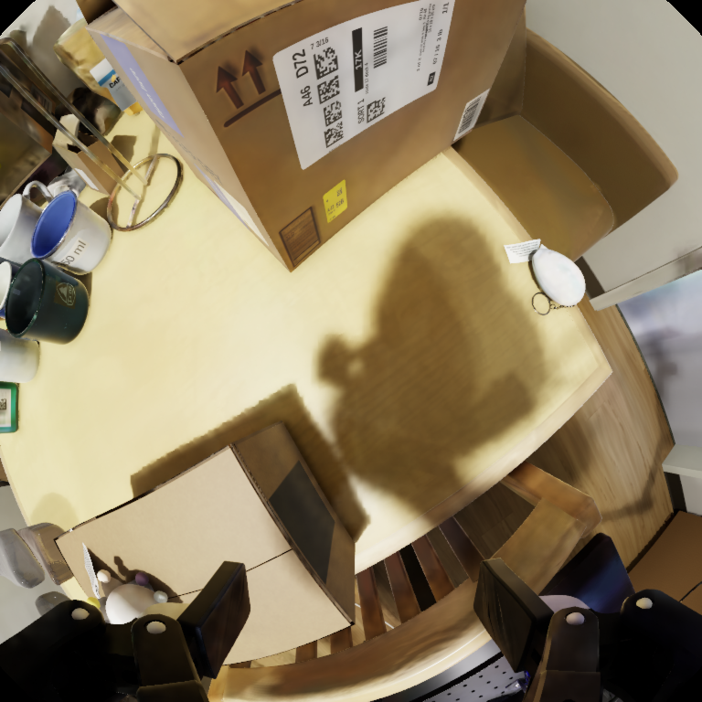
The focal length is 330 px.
### Tell me which of the point at (156, 558) and the metal paper towel holder at pixel (101, 138) sits nearer to the lens. Answer in a sentence.
Of the two, the point at (156, 558) and the metal paper towel holder at pixel (101, 138), the one nearest the camera is the point at (156, 558).

### How far away does the dark green mug at pixel (52, 317) sit from the point where this was shot, in mm? Answer in a sentence.
From the lens, the dark green mug at pixel (52, 317) is about 276 mm away.

### Is the point at (586, 377) nearer to the camera than the point at (620, 164), or the other way round? Answer in a sentence.
Between the point at (620, 164) and the point at (586, 377), the one more in the foreground is the point at (586, 377).

### Need depth of the white mug at pixel (70, 235) from the camera. Use mm. Answer in a sentence.
By my estimate, the white mug at pixel (70, 235) is 276 mm from the camera.

### The point at (382, 162) — depth, in mm? Answer in a sentence.
From where the picture was taken, the point at (382, 162) is about 280 mm away.

### What's the camera depth reading for the plush toy at pixel (560, 286), in mm? Answer in a sentence.
The scene depth at the plush toy at pixel (560, 286) is 298 mm.

